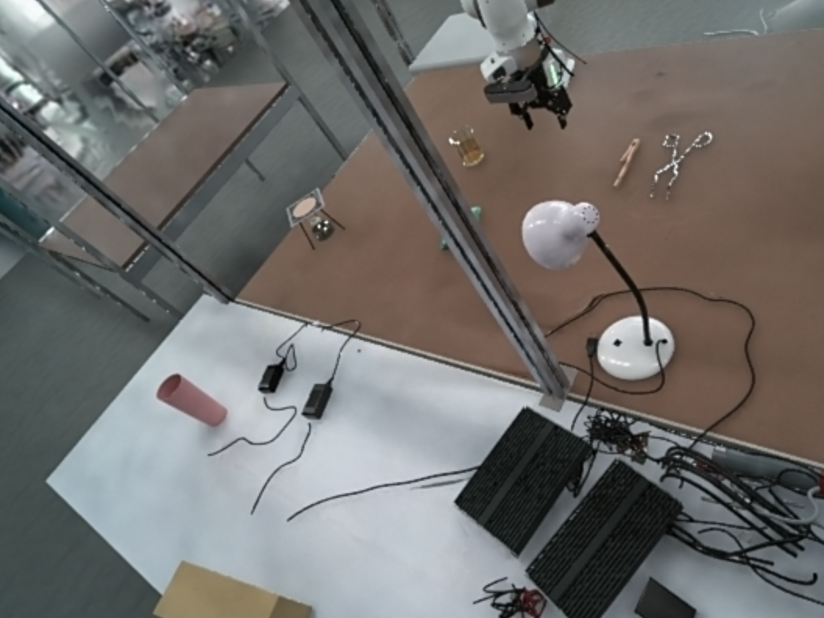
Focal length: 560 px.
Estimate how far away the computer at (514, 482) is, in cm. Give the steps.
Real span ≈ 22.8 cm
Endpoints: (483, 531), (554, 421)
Span in the image = √((554 - 483)² + (531 - 421)²) = 131 px
Depth = focal length · real span / span in the image = 560 · 22.8 / 131 = 97.5 cm
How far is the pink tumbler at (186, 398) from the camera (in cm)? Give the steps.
Real span ≈ 17.8 cm
Endpoints: (162, 382), (222, 422)
Span in the image = √((222 - 162)² + (422 - 382)²) = 72 px
Depth = focal length · real span / span in the image = 560 · 17.8 / 72 = 138.4 cm
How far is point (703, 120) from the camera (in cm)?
141.0
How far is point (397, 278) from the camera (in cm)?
152.6
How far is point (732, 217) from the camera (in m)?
1.190
